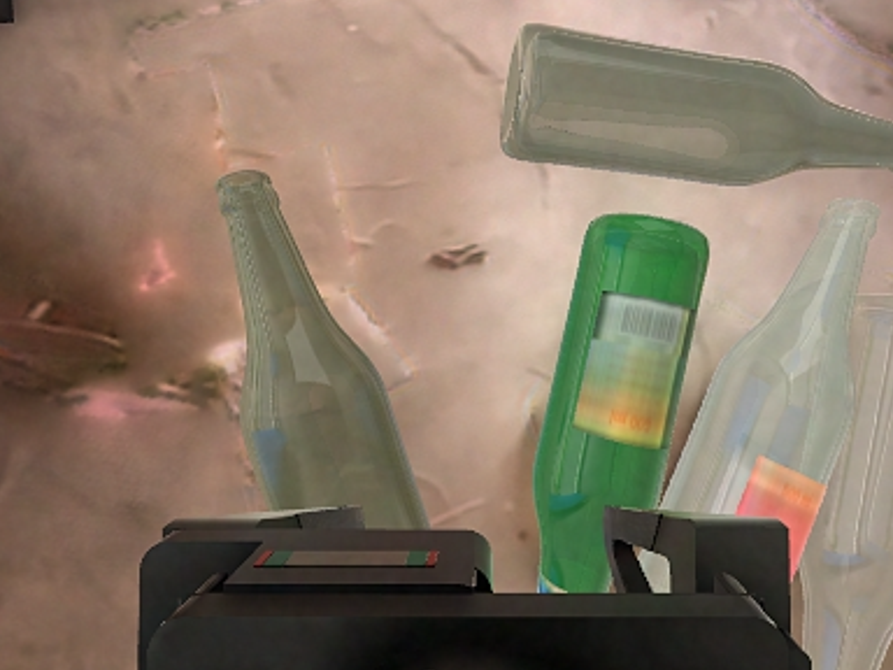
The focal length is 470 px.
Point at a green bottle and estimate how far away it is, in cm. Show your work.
Position in the image: (643, 382)
Opposite edges: (549, 394), (676, 420)
Span in the image = √((676 − 549)² + (420 − 394)²) = 130 px
Physical span ≈ 6.7 cm
Depth = focal length × physical span / span in the image = 470 × 6.7 / 130 = 24.2 cm
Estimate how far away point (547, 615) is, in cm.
7.5
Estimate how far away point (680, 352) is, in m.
0.241
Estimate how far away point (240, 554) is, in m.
0.095
